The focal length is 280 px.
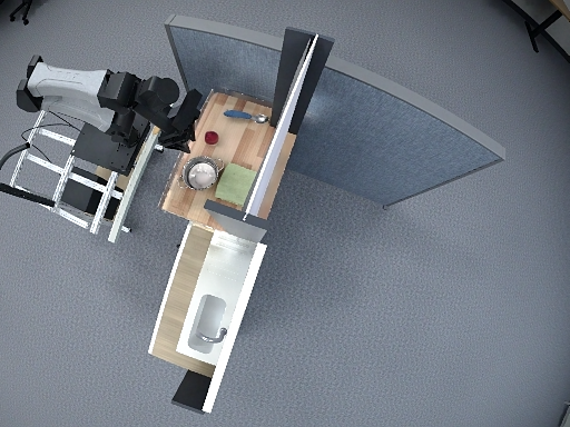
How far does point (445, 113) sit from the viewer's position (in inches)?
24.82

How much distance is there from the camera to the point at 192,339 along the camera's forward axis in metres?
0.738

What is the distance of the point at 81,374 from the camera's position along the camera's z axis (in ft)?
3.648

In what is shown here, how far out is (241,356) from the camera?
1.256 metres

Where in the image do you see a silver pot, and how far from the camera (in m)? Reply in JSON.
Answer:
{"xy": [199, 171], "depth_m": 0.764}

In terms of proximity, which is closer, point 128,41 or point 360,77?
point 360,77

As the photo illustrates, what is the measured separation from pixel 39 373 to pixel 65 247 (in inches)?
34.10

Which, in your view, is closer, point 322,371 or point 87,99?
point 87,99

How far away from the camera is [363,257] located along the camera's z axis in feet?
4.608

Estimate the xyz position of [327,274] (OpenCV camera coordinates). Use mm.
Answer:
(214, 303, 1370)

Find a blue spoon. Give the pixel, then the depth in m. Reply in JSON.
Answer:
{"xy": [261, 120], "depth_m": 0.809}

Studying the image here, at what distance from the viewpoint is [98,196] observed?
1.006m

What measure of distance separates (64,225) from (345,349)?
1.677 m

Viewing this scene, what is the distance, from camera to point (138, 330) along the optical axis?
1209 mm

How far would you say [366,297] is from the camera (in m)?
1.375

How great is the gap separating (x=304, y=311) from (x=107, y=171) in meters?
1.222

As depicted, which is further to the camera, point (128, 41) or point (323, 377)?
point (128, 41)

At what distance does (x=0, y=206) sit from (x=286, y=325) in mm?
1972

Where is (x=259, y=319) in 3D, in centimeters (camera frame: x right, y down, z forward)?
(-12.2, 51.6, 129.6)
